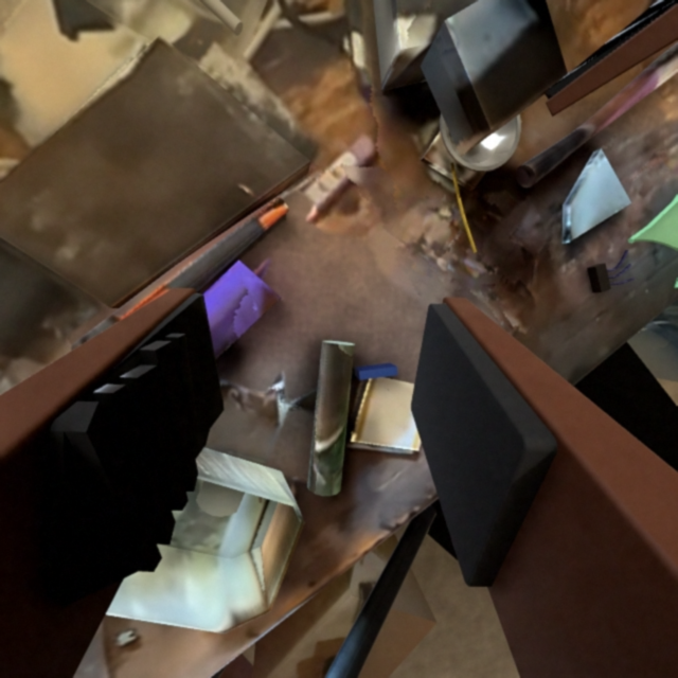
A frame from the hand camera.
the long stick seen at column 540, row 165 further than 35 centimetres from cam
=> no
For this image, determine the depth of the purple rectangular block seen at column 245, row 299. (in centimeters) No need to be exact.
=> 14 centimetres
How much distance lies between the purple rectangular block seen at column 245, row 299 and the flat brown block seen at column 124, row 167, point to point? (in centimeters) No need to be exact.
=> 6 centimetres
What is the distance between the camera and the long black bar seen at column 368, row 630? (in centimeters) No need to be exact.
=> 14 centimetres
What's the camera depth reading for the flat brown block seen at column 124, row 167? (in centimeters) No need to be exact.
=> 12 centimetres
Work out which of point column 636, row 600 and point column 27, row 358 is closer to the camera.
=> point column 636, row 600
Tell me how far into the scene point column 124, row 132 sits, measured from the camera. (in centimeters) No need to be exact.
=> 12 centimetres
